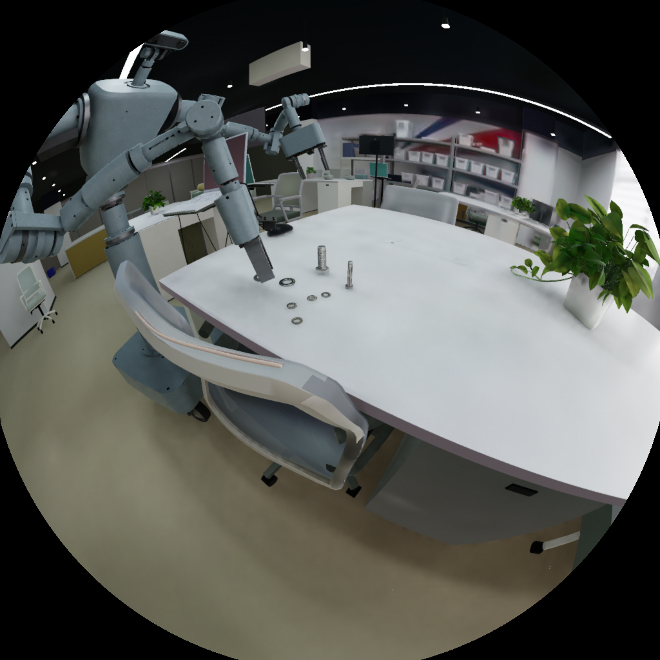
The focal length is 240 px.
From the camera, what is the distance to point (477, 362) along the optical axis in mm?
317

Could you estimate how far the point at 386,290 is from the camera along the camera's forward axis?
0.480 m

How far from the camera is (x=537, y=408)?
0.779 ft

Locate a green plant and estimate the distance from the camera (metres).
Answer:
(584, 300), 0.373 metres

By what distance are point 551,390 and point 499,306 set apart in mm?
242

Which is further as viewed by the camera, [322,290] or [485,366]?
[322,290]

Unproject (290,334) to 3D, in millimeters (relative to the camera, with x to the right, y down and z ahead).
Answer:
(-63, 8, 373)

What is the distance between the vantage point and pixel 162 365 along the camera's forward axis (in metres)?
0.800

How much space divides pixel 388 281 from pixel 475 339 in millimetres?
233

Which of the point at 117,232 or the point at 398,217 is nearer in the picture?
the point at 117,232

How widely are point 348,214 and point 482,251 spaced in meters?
0.647

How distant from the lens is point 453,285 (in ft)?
1.666

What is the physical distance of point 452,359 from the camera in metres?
0.324

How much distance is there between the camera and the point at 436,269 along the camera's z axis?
22.64 inches

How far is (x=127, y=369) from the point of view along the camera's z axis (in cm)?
76.9

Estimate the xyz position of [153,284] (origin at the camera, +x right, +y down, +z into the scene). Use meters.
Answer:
(-0.723, -0.186, 0.768)

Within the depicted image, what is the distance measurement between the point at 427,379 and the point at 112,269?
3.445 ft

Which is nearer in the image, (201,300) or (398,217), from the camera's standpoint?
(201,300)
